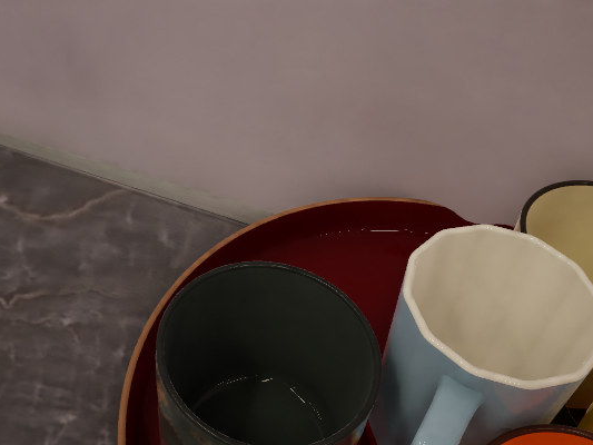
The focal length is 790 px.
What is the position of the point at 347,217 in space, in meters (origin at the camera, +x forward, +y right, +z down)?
(0.482, 0.031, -0.003)

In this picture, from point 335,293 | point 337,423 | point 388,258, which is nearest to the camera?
point 335,293

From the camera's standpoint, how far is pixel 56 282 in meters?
0.44

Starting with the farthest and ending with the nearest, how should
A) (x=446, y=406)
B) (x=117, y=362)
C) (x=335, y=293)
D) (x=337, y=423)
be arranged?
(x=117, y=362) → (x=337, y=423) → (x=335, y=293) → (x=446, y=406)

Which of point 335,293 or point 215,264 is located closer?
point 335,293

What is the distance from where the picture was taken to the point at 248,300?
36.2 centimetres

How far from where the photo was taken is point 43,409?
15.25 inches

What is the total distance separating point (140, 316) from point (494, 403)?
0.21 metres

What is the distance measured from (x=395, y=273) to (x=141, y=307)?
0.488 ft

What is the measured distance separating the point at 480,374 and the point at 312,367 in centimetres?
10.9

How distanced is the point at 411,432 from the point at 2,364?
0.21 metres

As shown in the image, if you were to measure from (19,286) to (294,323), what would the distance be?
168mm

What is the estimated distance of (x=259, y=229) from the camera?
454 mm

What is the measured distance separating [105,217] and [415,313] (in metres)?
0.24

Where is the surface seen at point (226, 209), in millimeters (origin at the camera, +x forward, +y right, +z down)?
(519, -46, -8)

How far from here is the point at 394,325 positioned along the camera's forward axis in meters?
0.33

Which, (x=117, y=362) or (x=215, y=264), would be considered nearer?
(x=117, y=362)

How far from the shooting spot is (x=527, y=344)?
370 mm

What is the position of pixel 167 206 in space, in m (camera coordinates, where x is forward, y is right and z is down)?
(0.497, -0.081, -0.010)

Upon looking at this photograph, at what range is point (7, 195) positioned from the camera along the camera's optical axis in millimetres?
486

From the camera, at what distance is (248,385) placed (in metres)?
0.39

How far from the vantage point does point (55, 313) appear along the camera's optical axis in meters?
0.43

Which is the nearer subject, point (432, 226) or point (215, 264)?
point (215, 264)
